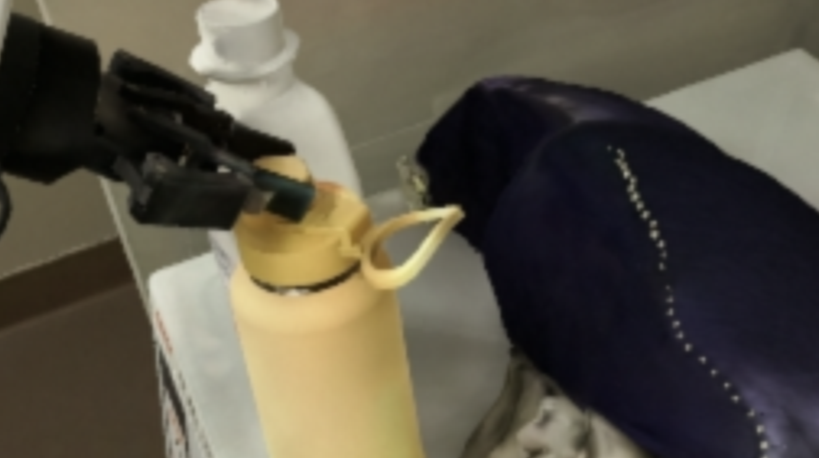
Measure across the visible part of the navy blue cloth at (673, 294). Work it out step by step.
Actual span ≈ 19.9 cm
Edge pixels: (598, 415), (755, 165)
Apparent span = √((755 - 598)² + (415 - 165)²) = 295 px
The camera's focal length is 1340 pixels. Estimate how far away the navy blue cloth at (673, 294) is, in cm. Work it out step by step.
Distance = focal length · actual span / apparent span = 1340 · 19.9 / 295 = 90.4 cm
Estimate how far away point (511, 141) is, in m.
1.047
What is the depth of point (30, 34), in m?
0.616
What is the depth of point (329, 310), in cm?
70.7
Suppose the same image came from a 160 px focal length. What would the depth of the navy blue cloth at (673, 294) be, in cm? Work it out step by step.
Distance = focal length · actual span / apparent span = 160 · 19.9 / 295 = 10.8 cm
